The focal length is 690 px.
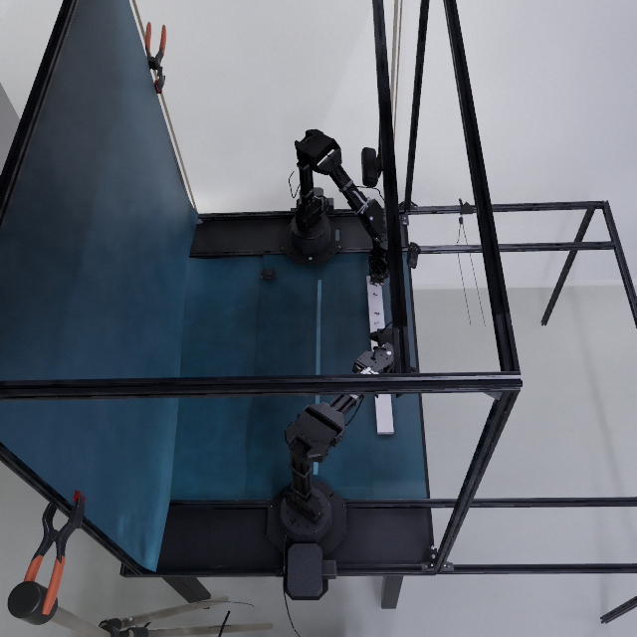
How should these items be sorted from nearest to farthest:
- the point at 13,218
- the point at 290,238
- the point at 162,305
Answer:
the point at 13,218 < the point at 162,305 < the point at 290,238

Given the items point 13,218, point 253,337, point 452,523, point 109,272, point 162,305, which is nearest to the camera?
point 13,218

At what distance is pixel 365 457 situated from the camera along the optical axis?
1.878 m

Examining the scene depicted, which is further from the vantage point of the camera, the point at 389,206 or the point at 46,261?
the point at 46,261

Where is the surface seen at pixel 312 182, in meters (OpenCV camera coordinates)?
(-0.019, -0.408, 2.060)

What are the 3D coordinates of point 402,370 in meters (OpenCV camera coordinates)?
(0.107, 0.067, 0.873)

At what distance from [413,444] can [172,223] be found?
974 millimetres

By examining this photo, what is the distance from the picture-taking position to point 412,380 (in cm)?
86.5

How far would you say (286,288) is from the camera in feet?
7.223

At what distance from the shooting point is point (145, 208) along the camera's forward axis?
5.976ft

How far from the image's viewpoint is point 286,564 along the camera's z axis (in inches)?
67.21

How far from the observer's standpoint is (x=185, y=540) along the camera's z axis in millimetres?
1781

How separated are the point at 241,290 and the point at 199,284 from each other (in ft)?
0.464

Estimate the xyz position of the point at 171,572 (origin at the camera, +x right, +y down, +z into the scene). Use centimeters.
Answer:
(-36.8, 63.8, 171.9)

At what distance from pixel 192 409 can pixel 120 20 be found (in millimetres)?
1042

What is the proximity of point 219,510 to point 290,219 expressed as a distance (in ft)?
3.349

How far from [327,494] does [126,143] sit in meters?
1.024

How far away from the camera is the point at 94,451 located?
1398mm

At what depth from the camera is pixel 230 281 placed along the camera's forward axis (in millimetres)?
2229

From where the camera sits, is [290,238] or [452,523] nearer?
[452,523]

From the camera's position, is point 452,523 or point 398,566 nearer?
point 452,523

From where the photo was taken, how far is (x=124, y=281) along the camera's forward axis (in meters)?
1.632

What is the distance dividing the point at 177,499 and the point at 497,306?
3.975 ft
